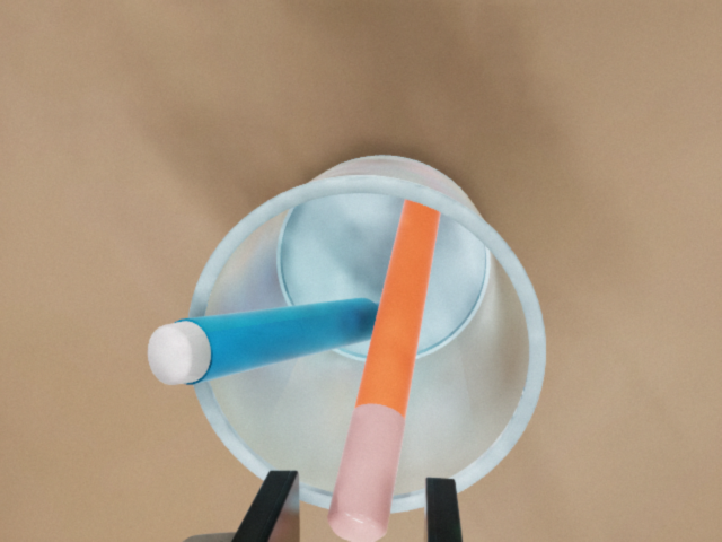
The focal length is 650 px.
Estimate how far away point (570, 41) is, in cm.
22.9
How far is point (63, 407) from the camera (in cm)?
28.3
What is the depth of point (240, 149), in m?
0.25
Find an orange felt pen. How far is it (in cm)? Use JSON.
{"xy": [395, 350], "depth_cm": 18.7}
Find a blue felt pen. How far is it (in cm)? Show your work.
Location: (333, 326)
Opposite edges: (261, 309), (268, 365)
Apparent size = √((268 - 261)² + (365 - 309)²) = 56 px
Actual size ≈ 1.5 cm
Depth = focal length × actual size / apparent size = 650 × 1.5 / 56 = 17.4 cm
